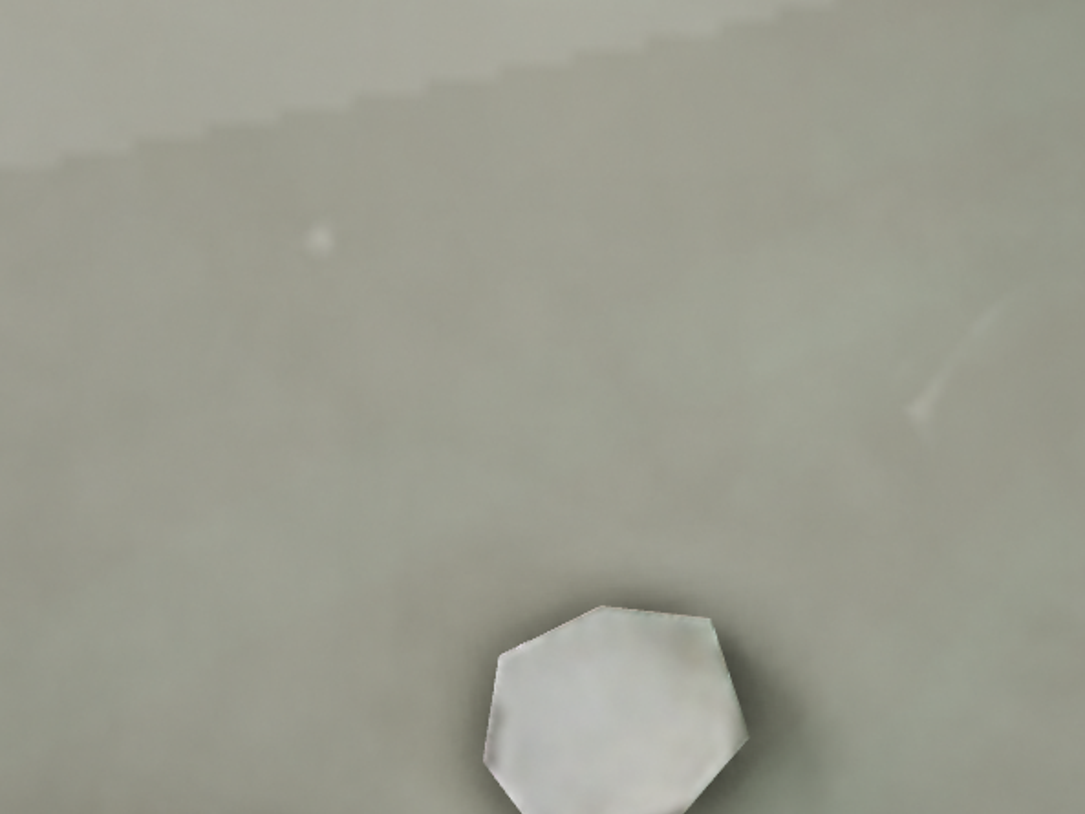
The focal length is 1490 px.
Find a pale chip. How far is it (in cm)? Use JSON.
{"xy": [602, 725], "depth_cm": 13.6}
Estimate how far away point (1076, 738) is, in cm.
14.1
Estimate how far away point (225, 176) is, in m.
0.153
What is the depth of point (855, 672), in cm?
14.2
